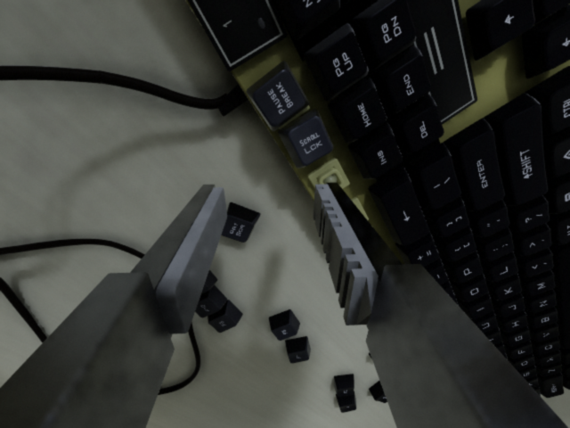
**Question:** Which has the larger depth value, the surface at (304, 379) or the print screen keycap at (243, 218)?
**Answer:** surface at (304, 379)

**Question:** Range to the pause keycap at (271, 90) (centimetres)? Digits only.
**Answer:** 8

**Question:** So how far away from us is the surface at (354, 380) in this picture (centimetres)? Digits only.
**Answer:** 23

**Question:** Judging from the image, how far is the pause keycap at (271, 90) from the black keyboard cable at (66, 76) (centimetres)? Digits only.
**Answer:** 6

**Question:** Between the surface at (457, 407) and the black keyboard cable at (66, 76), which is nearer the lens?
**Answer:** surface at (457, 407)

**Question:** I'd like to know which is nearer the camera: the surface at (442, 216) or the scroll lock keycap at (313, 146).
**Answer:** scroll lock keycap at (313, 146)

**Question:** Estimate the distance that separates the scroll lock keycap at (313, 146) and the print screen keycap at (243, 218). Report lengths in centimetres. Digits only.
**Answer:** 5

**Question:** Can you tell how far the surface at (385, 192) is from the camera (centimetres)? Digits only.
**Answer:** 11

